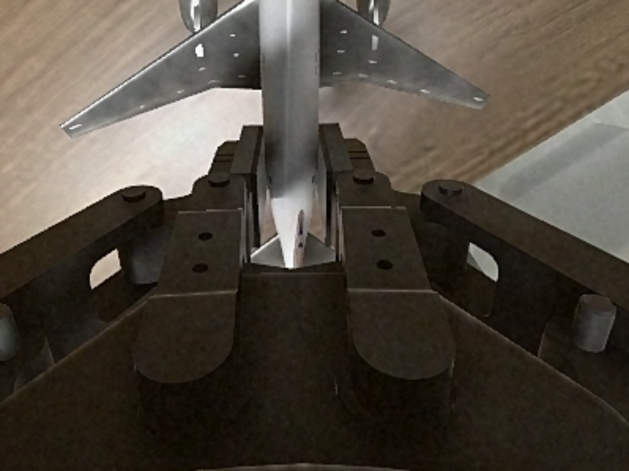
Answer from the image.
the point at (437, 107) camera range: 245 mm
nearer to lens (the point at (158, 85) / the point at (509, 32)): the point at (158, 85)
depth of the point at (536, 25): 229 mm
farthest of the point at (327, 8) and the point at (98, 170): the point at (98, 170)
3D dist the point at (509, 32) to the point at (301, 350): 214 mm
